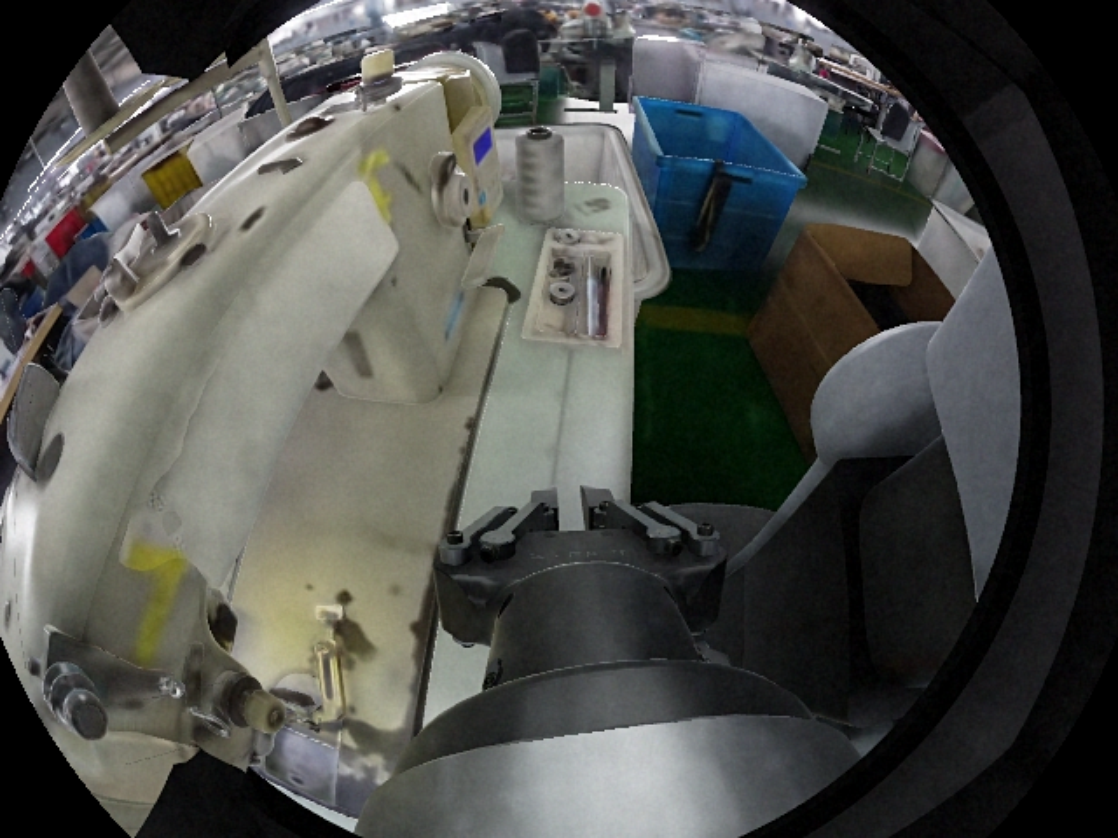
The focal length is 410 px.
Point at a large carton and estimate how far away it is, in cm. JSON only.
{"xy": [830, 313], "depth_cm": 89.1}
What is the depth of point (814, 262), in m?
0.905
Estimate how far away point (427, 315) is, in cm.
28.8
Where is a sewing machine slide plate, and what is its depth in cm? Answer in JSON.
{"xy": [310, 758], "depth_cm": 18.1}
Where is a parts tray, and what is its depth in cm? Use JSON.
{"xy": [565, 327], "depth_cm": 39.0}
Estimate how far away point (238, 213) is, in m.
0.118
